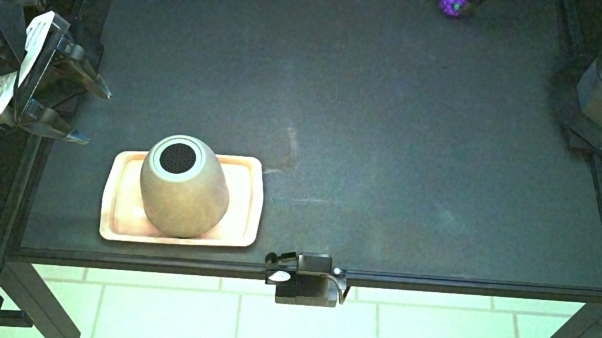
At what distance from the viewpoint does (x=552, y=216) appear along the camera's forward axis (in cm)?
101.1

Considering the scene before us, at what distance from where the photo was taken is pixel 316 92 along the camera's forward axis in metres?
1.120

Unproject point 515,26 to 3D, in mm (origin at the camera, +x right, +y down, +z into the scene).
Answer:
(379, -253, 1215)

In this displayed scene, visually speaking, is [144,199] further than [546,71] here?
No

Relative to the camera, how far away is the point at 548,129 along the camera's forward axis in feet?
3.594

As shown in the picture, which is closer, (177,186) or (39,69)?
(39,69)

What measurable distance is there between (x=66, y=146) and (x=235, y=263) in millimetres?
328

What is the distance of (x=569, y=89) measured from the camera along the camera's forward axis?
110.3cm

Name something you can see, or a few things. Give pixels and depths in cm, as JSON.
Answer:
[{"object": "tray", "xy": [124, 226], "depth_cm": 97.6}, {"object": "container", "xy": [184, 205], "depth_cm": 91.0}]

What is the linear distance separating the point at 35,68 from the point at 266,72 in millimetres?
429

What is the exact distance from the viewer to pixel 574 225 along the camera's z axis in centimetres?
100.5

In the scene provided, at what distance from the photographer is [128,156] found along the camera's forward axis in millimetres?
1030

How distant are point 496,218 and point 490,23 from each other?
394mm

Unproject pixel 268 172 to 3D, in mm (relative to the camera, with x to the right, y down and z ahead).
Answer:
(-49, 6, 1035)

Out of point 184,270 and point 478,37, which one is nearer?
point 184,270

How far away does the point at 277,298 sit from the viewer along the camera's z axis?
0.938 metres

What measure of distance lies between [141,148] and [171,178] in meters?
0.181

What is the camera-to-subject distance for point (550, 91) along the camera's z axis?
3.732ft
